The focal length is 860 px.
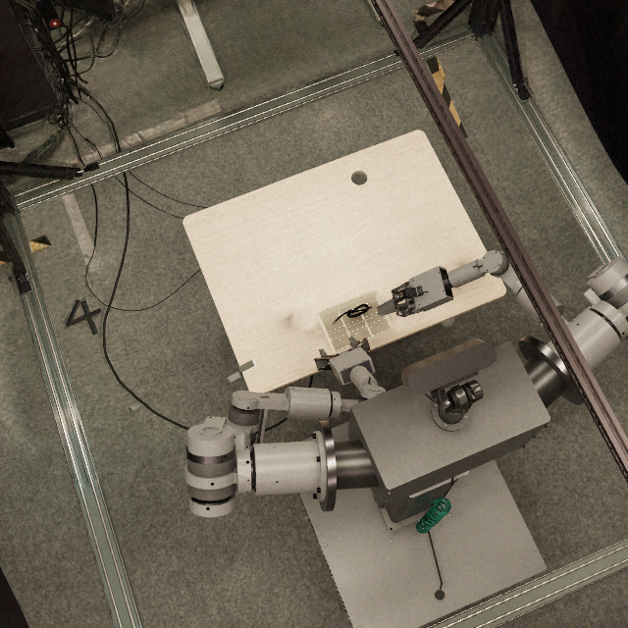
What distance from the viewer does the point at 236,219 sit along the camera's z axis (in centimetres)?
257.9

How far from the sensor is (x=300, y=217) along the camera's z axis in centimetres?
257.7

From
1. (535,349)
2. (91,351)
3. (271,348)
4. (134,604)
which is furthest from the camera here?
(91,351)

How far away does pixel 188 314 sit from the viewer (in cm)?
314.8

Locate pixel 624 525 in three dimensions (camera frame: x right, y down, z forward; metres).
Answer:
(1.036, 0.705, 2.872)

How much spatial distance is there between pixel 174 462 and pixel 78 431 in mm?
354

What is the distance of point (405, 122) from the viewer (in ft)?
11.153

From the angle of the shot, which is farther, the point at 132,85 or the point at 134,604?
the point at 132,85

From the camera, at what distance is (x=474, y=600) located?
7.874 feet

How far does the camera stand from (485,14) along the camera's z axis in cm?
339.8

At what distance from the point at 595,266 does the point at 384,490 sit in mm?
1947

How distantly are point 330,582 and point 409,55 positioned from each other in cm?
205.6

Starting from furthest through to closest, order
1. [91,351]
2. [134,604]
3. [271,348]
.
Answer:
[91,351] > [134,604] > [271,348]

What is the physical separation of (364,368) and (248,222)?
0.706 m

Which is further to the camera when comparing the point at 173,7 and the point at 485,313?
the point at 173,7

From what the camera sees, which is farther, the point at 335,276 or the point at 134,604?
the point at 134,604

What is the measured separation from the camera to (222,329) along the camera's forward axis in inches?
123.10

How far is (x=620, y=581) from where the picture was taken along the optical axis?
2.813 m

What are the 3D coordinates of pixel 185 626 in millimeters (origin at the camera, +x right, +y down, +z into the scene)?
(-415, 1013, 2791)

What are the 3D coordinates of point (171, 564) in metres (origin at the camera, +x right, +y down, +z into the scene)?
(-0.474, 0.832, 2.856)

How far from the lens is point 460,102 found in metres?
3.425

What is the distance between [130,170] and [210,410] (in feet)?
3.331

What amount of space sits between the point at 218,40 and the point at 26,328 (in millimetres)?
1405
